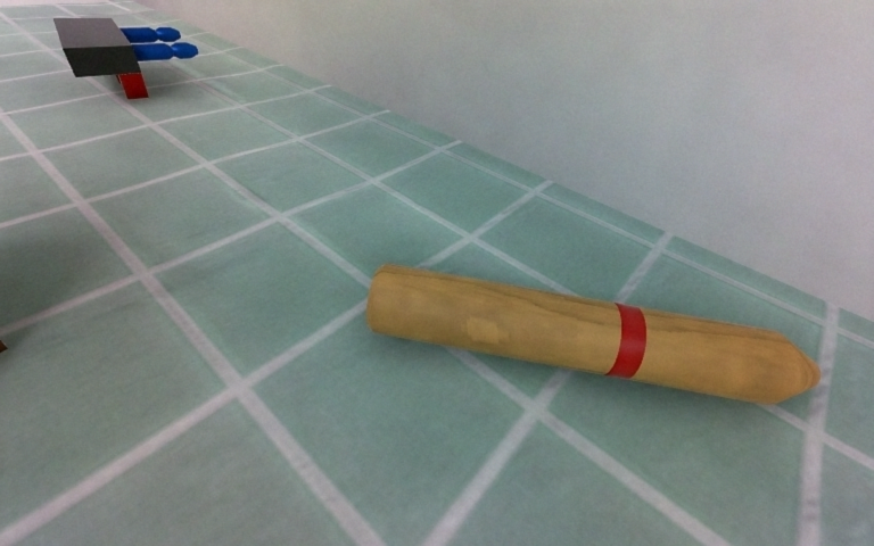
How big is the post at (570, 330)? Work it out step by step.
Physical span ≈ 9.2 cm
Opposite edges: (368, 294), (820, 376)
Apparent span = √((820 − 368)² + (376 − 294)²) = 459 px
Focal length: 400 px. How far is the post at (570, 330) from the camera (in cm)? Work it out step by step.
Distance from the camera = focal length × physical span ÷ apparent span = 400 × 9.2 ÷ 459 = 8.0 cm
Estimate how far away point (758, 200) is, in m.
0.119
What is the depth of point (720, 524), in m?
0.069
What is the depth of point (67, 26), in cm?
18.5
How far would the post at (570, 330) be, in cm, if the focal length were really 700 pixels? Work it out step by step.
Distance from the camera = focal length × physical span ÷ apparent span = 700 × 9.2 ÷ 459 = 14.0 cm
